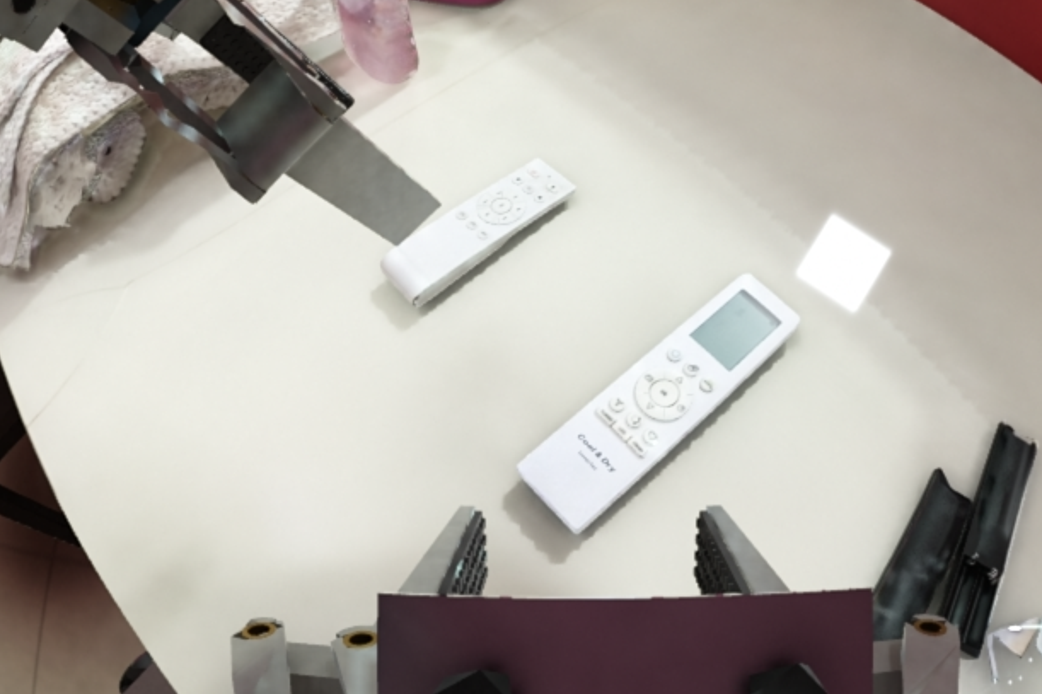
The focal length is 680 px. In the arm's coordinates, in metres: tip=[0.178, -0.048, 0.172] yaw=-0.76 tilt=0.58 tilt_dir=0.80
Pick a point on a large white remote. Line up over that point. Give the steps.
Large white remote: at (575, 457)
Spot straight below the gripper: (585, 609)
Error right in the picture ≈ -0.006 m
Error up in the picture ≈ 0.079 m
Picture right, in the arm's axes = (cos(yaw), sin(yaw)) = (cos(-0.76), sin(-0.76)) = (0.725, -0.689)
Picture up, in the arm's axes = (-sin(yaw), cos(yaw)) = (0.689, 0.725)
Move = error right × picture right + error up × picture up = -0.006 × (0.725, -0.689) + 0.079 × (0.689, 0.725) = (0.050, 0.061) m
Goal = tip + move = (0.178, -0.048) + (0.050, 0.061) = (0.228, 0.013) m
Length of the move = √(0.050² + 0.061²) = 0.079 m
Lined up to begin with (within 0.02 m)? 0.079 ≥ 0.02, so no
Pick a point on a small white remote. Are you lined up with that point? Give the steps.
Small white remote: at (423, 261)
Spot straight below the gripper: (585, 609)
Error right in the picture ≈ -0.100 m
Error up in the picture ≈ 0.207 m
Picture right, in the arm's axes = (cos(yaw), sin(yaw)) = (cos(-0.76), sin(-0.76)) = (0.725, -0.689)
Picture up, in the arm's axes = (-sin(yaw), cos(yaw)) = (0.689, 0.725)
Move = error right × picture right + error up × picture up = -0.100 × (0.725, -0.689) + 0.207 × (0.689, 0.725) = (0.070, 0.219) m
Goal = tip + move = (0.178, -0.048) + (0.070, 0.219) = (0.248, 0.171) m
Length of the move = √(0.070² + 0.219²) = 0.230 m
Lined up (within 0.02 m)? 0.230 ≥ 0.02, so no
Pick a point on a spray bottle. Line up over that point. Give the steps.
Spray bottle: at (391, 46)
Spot straight below the gripper: (585, 609)
Error right in the picture ≈ -0.149 m
Error up in the picture ≈ 0.403 m
Picture right, in the arm's axes = (cos(yaw), sin(yaw)) = (cos(-0.76), sin(-0.76)) = (0.725, -0.689)
Picture up, in the arm's axes = (-sin(yaw), cos(yaw)) = (0.689, 0.725)
Move = error right × picture right + error up × picture up = -0.149 × (0.725, -0.689) + 0.403 × (0.689, 0.725) = (0.170, 0.395) m
Goal = tip + move = (0.178, -0.048) + (0.170, 0.395) = (0.348, 0.347) m
Length of the move = √(0.170² + 0.395²) = 0.430 m
Lined up to begin with (within 0.02 m)? 0.430 ≥ 0.02, so no
